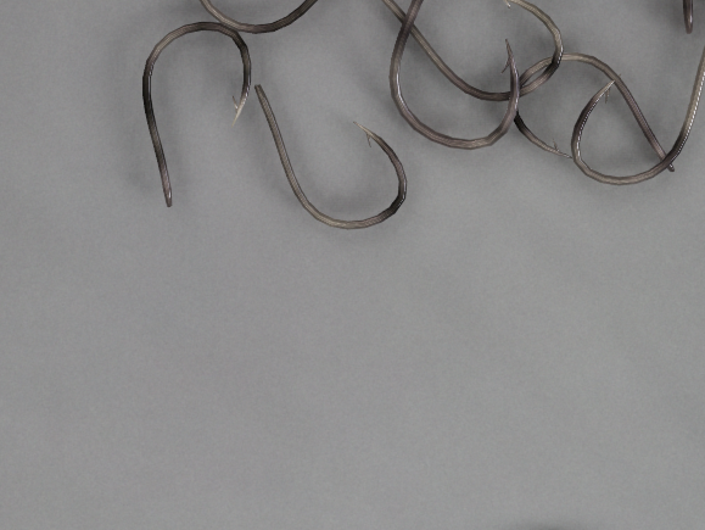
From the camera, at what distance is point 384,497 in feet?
0.45

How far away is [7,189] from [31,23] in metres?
0.01

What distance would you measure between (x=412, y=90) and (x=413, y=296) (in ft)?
0.06

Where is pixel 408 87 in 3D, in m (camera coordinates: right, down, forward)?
(0.005, -0.016, 0.126)

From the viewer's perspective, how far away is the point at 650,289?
5.25 inches

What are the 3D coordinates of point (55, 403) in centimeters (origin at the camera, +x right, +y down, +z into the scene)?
(-2.8, 1.3, 13.3)

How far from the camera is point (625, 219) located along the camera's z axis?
13.1cm

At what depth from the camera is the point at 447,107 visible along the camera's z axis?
0.13 m

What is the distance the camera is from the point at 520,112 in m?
0.13

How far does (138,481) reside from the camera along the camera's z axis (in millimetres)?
136

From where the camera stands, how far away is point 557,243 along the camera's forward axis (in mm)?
131

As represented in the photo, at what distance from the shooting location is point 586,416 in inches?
5.39

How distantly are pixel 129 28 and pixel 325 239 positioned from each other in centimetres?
2.6

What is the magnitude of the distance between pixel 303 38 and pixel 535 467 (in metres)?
0.05

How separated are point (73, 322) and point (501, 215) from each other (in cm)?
4.0

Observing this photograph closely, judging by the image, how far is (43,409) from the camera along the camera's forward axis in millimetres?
133

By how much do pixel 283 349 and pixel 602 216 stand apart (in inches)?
1.24

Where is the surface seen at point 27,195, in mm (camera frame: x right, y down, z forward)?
(-29, -6, 127)
